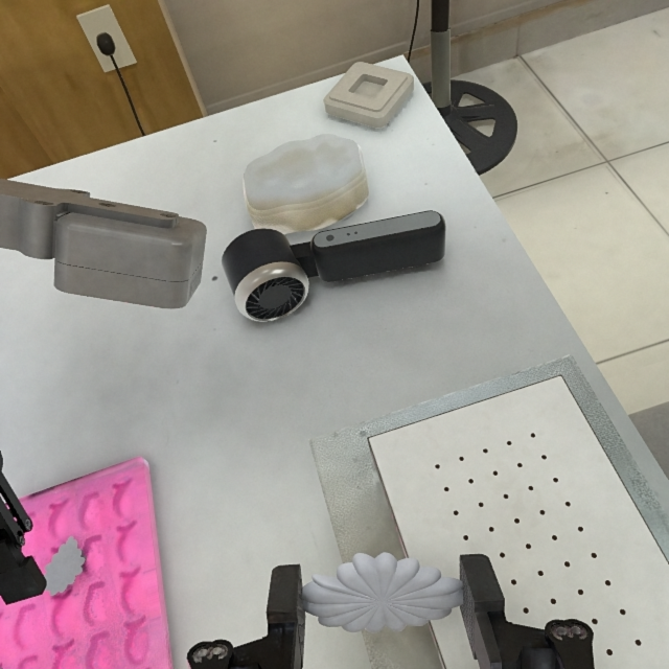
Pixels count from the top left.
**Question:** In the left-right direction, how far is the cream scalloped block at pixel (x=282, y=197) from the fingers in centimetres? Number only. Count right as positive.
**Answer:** -5.3

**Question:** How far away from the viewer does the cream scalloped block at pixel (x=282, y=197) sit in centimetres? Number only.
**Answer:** 50.8

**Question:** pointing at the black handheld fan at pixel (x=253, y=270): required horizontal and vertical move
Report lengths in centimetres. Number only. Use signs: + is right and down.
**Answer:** [-6.9, -2.9]

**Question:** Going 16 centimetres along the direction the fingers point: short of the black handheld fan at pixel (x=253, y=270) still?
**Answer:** yes

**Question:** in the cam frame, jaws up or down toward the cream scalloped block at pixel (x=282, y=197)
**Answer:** up

